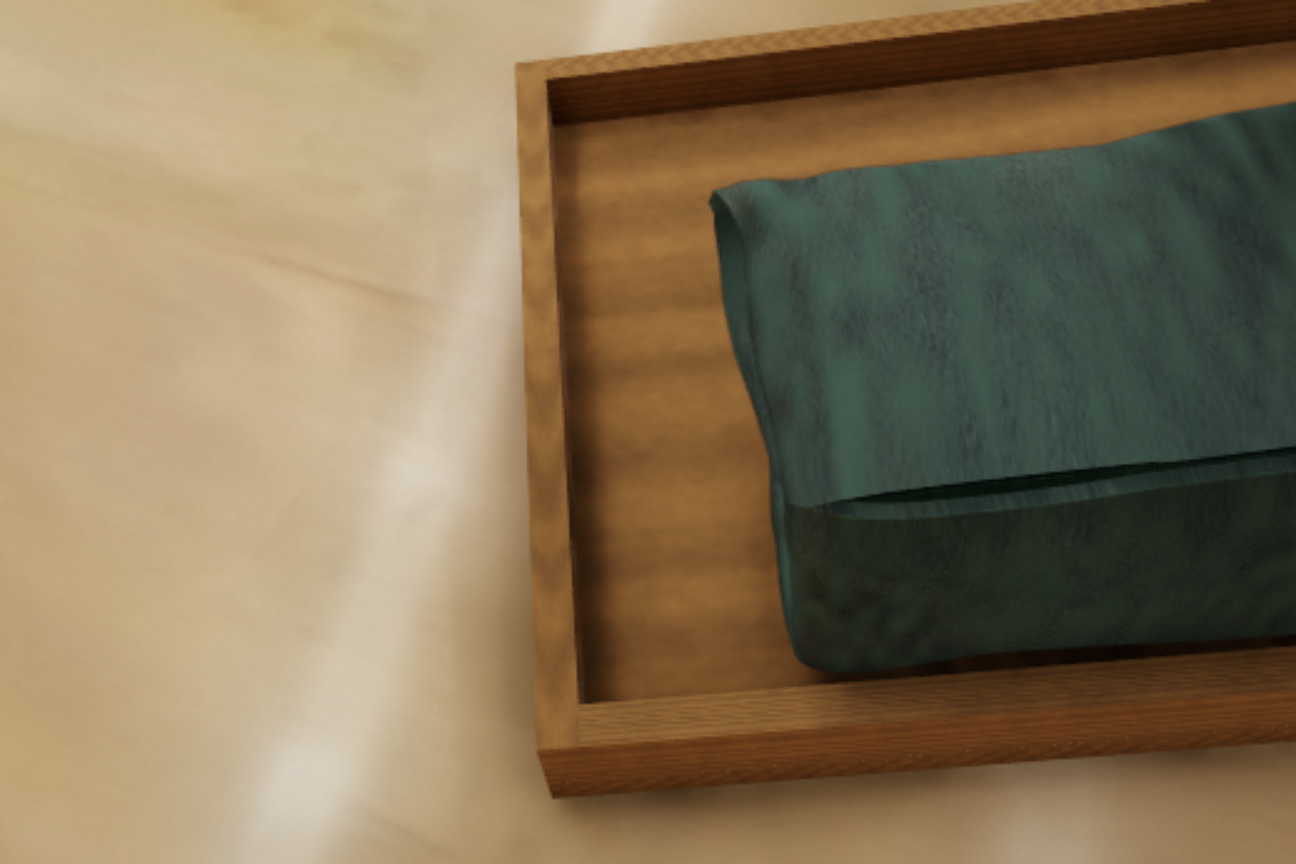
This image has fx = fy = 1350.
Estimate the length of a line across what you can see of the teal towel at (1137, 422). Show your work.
Actual size ≈ 8.7 cm
Edges: (1097, 145), (1170, 644)
Size in pixels = √((1170 - 1097)² + (644 - 145)²) = 504 px
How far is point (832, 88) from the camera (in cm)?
36.1
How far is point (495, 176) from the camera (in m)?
0.37
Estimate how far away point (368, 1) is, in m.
0.43
